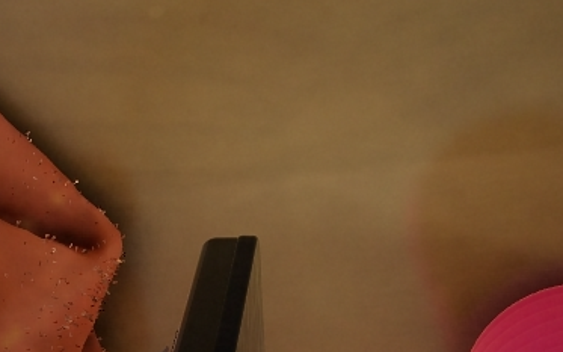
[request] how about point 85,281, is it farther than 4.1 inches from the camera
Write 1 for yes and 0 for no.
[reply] 1
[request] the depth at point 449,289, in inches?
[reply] Approximately 11.5 inches
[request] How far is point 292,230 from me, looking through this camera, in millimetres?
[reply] Approximately 288 millimetres
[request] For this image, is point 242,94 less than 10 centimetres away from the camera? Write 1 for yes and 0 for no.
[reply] 0
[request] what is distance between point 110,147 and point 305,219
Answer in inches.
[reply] Approximately 1.9 inches
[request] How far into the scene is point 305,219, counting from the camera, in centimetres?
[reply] Approximately 28.6 centimetres
